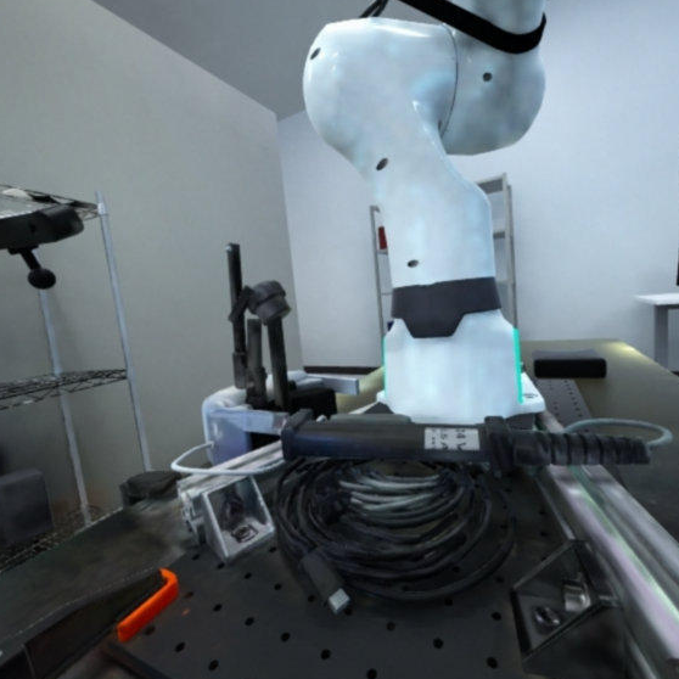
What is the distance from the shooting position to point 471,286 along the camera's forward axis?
32.0cm

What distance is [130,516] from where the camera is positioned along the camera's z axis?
0.346 meters

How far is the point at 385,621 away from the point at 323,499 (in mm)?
80

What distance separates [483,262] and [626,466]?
0.791 feet

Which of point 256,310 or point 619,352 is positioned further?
point 619,352

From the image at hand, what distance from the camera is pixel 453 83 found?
30.5 cm

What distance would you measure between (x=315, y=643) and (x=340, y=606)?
0.79 inches

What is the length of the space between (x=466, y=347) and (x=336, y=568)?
0.215 m

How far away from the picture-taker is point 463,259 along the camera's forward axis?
31.8cm

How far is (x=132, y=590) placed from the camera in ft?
0.686

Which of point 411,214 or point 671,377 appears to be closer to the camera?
point 411,214

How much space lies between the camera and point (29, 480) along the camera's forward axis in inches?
53.32

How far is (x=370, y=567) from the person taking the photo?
0.202 m

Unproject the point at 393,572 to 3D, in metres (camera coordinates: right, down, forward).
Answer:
(0.032, 0.131, 0.194)

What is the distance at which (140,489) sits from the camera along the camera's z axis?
1.153 feet

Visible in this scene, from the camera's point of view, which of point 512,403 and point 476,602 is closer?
point 476,602

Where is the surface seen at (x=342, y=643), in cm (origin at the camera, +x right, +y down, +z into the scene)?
(0.3, 15.7, 17.9)
